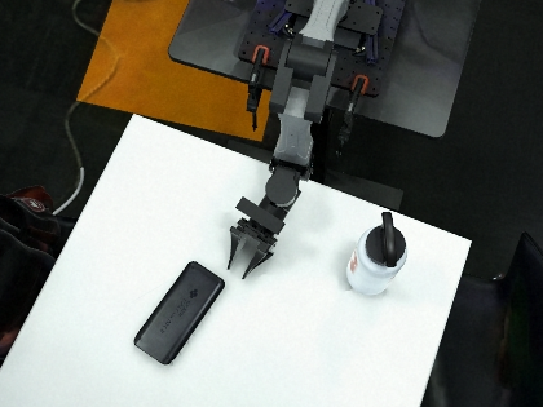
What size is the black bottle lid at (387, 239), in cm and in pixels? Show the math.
True size ≈ 7.2 cm
Opposite edges: (374, 262), (396, 227)
Size in the image = √((396 - 374)² + (262 - 227)²) = 41 px
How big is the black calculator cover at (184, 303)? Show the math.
True size ≈ 19.1 cm
Opposite edges: (149, 355), (208, 270)
Size in the image = √((208 - 149)² + (355 - 270)²) = 103 px
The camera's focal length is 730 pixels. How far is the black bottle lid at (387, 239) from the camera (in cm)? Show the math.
Distance from the camera = focal length × true size / size in the image = 730 × 7.2 / 41 = 128.2 cm
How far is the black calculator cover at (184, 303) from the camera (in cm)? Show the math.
Distance from the camera = focal length × true size / size in the image = 730 × 19.1 / 103 = 135.4 cm
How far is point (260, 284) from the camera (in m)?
1.45
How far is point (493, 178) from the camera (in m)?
2.34
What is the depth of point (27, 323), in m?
1.39
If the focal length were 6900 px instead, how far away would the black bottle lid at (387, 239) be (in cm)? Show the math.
Distance from the camera = focal length × true size / size in the image = 6900 × 7.2 / 41 = 1211.7 cm
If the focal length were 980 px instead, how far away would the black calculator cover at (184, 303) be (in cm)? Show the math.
Distance from the camera = focal length × true size / size in the image = 980 × 19.1 / 103 = 181.7 cm
